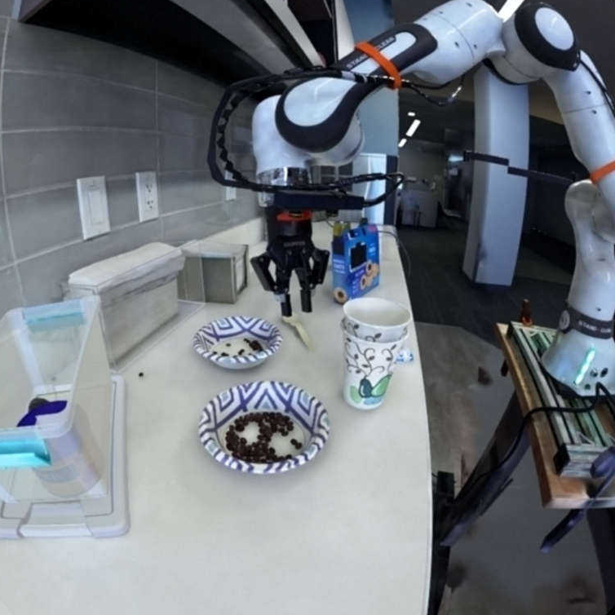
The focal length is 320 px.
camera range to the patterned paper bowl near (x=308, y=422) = 0.37 meters
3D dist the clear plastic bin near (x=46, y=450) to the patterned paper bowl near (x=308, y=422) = 0.29 meters
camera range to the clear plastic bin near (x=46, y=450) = 0.16 meters
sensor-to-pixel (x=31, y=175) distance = 0.32 meters
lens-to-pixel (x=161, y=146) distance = 0.63 meters
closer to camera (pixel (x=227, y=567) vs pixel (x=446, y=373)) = Pixel (x=227, y=567)
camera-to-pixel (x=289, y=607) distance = 0.18 meters
